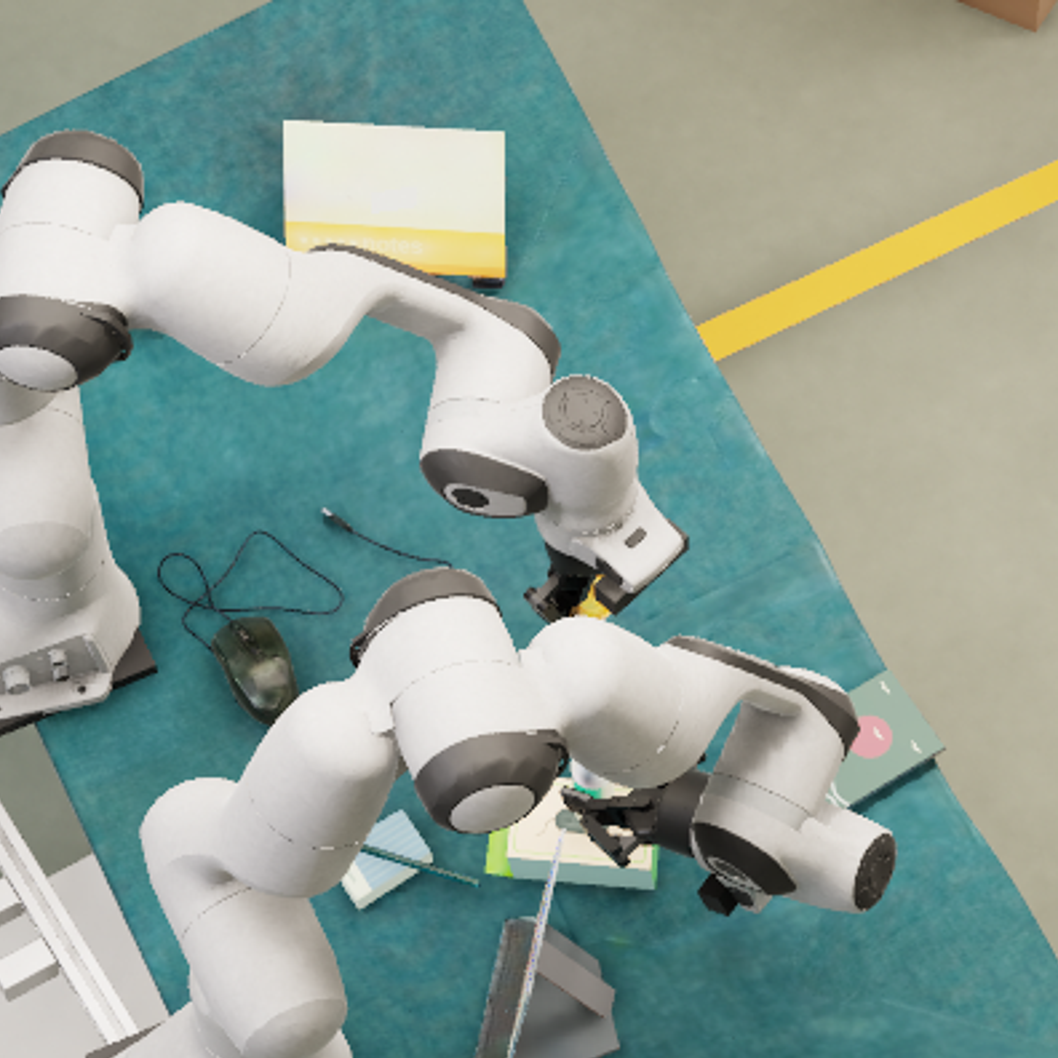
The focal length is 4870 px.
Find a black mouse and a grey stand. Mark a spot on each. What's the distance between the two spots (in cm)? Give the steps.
Black mouse: pixel (260, 642), depth ≈ 445.5 cm
Grey stand: pixel (533, 1016), depth ≈ 431.6 cm
Offset across the image ≈ 41.8 cm
Depth offset = 445.5 − 431.6 = 13.9 cm
Total distance = √(offset across the image² + depth offset²) = √(41.8² + 13.9²) = 44.1 cm
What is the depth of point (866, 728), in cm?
443.4
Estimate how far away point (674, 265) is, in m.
5.548
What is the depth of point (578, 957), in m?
4.342
